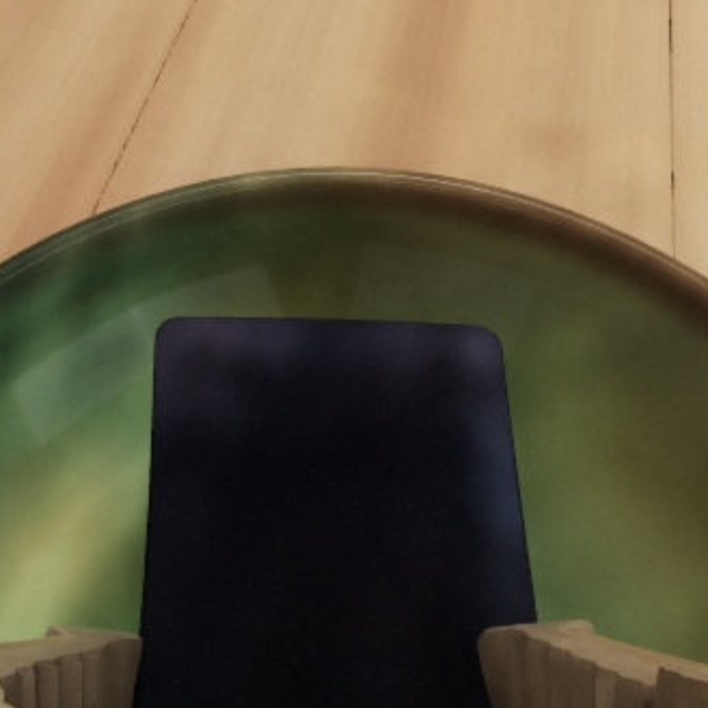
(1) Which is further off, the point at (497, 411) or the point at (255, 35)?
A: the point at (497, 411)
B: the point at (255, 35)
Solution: B: the point at (255, 35)
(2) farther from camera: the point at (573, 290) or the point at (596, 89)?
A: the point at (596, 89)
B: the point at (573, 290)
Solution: A: the point at (596, 89)
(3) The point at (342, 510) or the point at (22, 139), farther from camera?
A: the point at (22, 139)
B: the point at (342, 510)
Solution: A: the point at (22, 139)
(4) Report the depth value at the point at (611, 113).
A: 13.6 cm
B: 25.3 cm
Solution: B: 25.3 cm
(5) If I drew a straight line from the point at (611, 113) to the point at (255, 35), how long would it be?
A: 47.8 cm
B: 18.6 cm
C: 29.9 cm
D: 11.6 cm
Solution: D: 11.6 cm
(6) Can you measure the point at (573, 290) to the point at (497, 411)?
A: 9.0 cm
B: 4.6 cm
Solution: B: 4.6 cm
